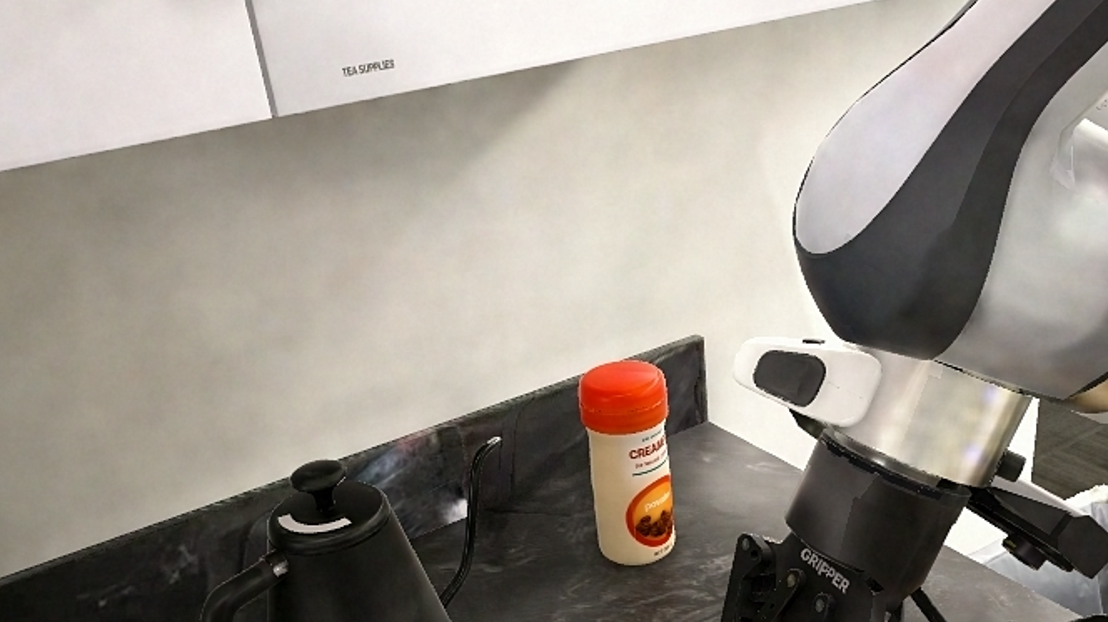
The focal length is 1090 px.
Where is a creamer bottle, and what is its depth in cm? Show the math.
Location: (616, 467)
Edges: (594, 497), (670, 490)
Apparent size = sqrt((670 - 594)**2 + (497 - 490)**2) = 76 px
Real size ~ 6.7 cm
Depth = focal length * real size / apparent size = 1090 * 6.7 / 76 = 96.1 cm
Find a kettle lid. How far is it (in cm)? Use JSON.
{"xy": [312, 526], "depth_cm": 69.1}
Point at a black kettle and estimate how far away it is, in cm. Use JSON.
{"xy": [376, 606], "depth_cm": 70.1}
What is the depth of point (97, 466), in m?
0.872
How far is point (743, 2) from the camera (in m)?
0.675
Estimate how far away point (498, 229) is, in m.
0.996
